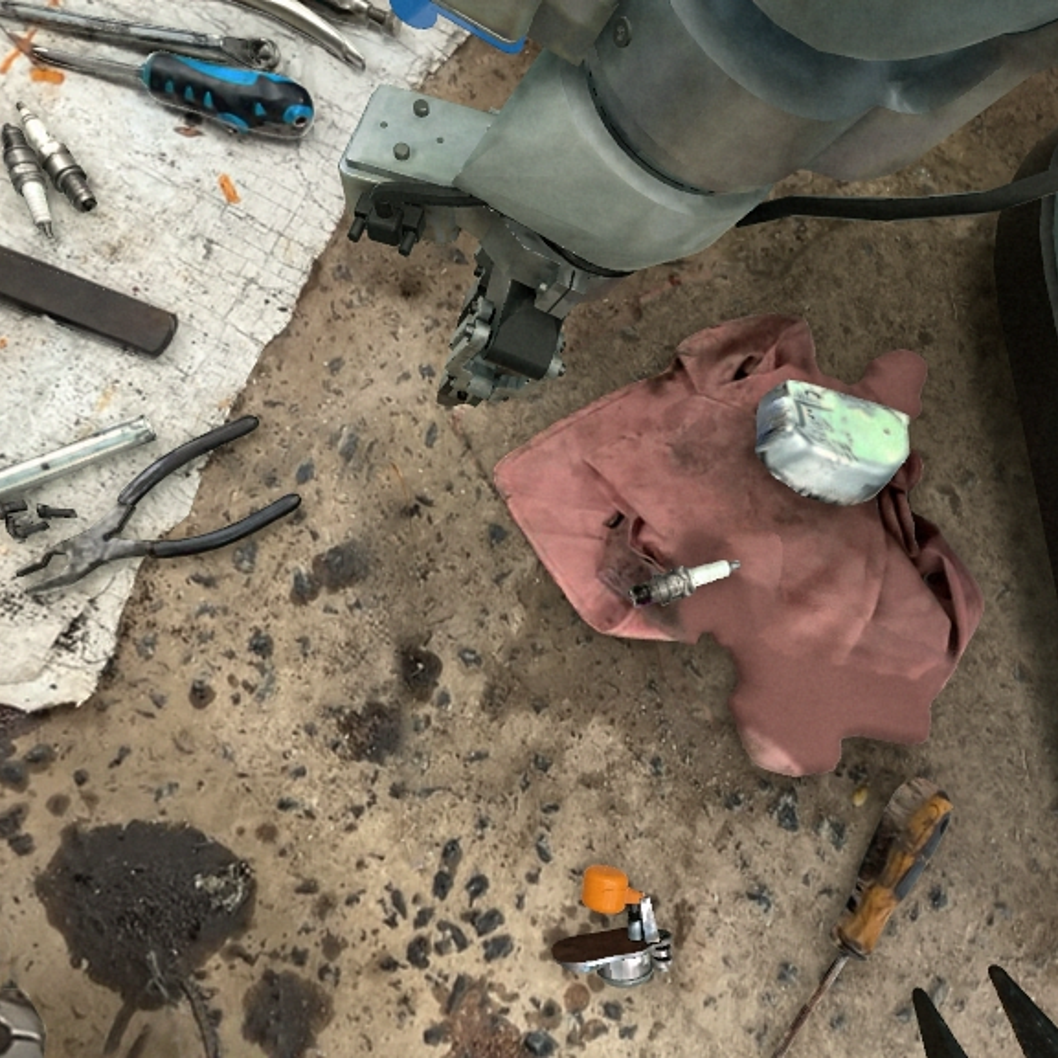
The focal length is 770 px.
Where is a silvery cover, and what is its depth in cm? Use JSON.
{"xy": [821, 454], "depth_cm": 48.1}
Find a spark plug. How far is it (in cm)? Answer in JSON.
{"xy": [50, 155], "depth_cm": 48.3}
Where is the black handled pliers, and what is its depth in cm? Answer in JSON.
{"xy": [78, 550], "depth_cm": 45.6}
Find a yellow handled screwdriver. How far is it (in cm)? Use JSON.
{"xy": [862, 919], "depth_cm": 46.7}
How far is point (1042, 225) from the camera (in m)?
0.48
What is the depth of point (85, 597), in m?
0.46
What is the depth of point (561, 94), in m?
0.21
